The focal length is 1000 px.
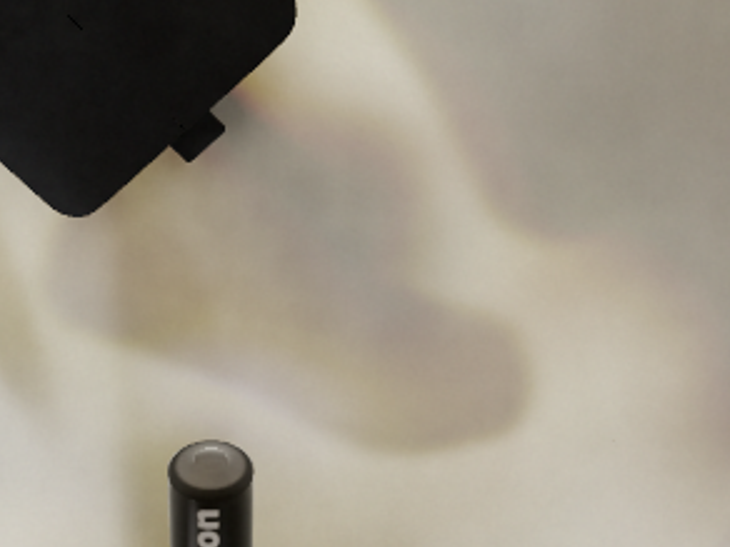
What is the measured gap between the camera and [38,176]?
0.101 meters

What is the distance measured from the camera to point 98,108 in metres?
0.098

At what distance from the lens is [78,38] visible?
9.4 cm

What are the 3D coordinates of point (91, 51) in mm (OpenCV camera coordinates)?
(-27, -22, 95)

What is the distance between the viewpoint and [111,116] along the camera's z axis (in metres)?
0.098

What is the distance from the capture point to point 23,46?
3.68 inches

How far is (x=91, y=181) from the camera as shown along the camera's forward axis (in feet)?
0.333

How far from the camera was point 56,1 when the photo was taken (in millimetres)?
92

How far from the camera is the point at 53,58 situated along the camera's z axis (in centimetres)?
9.5

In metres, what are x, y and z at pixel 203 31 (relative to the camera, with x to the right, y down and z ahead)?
(-0.016, -0.024, 0.095)

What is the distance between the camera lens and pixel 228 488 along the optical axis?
116 mm
